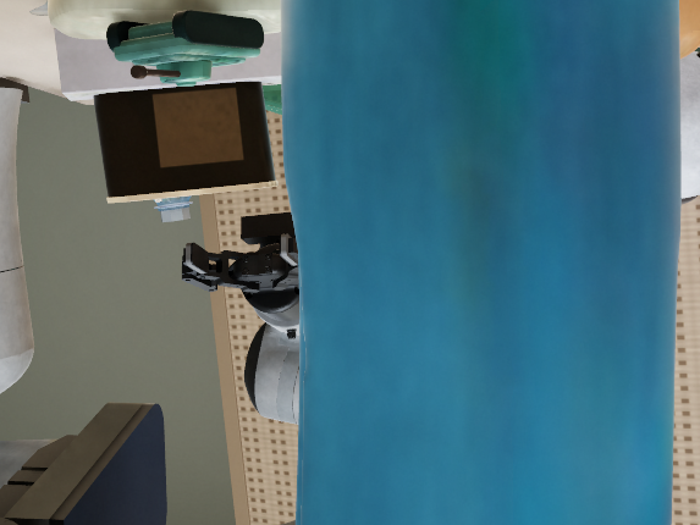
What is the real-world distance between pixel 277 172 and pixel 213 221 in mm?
173

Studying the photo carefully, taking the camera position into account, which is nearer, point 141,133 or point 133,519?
point 133,519

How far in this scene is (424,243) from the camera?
129 mm

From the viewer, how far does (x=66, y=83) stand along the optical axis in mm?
567

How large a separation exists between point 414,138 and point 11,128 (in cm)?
75.1

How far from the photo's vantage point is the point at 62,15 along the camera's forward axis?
0.420 meters

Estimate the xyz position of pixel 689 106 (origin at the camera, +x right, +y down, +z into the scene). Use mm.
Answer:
(214, -98, 637)

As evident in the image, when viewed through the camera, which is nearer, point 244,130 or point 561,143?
point 561,143

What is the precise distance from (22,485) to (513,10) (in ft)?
0.278

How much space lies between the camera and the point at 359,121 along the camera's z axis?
133 mm

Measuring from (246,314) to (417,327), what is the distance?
5.776 ft

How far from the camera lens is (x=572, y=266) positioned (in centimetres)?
12.8

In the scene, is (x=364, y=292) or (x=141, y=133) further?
(x=141, y=133)

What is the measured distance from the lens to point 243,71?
0.584 meters

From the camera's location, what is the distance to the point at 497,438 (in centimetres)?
12.7

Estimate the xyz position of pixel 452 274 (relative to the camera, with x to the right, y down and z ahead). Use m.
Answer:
(0.013, 0.001, 0.128)

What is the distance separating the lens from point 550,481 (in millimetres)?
127

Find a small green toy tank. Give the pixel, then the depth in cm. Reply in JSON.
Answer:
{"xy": [180, 50], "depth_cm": 39.9}

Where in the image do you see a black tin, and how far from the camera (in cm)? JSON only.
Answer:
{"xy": [144, 162], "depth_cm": 58.9}
